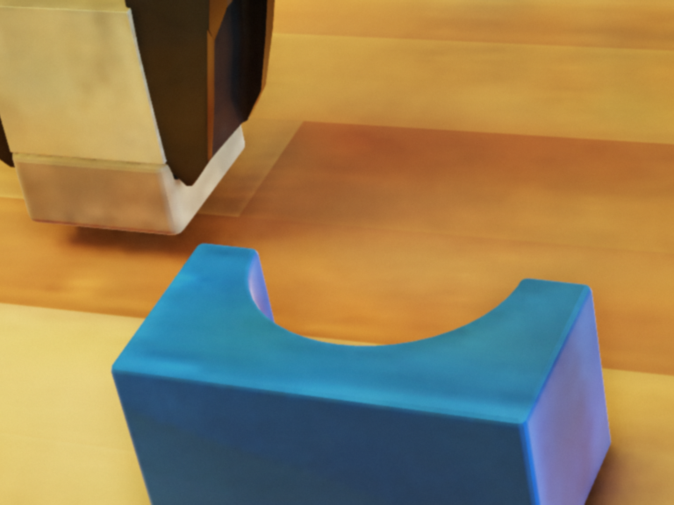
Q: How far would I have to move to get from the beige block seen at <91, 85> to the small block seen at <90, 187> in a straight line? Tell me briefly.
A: Close to 2.0 centimeters.
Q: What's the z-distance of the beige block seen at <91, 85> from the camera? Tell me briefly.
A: Maybe 34.1 centimeters.
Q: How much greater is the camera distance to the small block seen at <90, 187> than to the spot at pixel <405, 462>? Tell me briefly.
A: 7.7 centimeters.
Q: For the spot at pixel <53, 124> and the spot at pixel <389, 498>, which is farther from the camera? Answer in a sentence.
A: The spot at pixel <53, 124> is the more distant one.
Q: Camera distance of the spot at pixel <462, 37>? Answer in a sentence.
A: Its depth is about 40.3 centimeters.
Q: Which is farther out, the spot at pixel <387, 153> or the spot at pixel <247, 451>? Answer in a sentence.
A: The spot at pixel <387, 153> lies farther out.
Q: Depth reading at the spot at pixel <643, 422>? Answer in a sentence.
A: It's about 30.5 centimeters away.
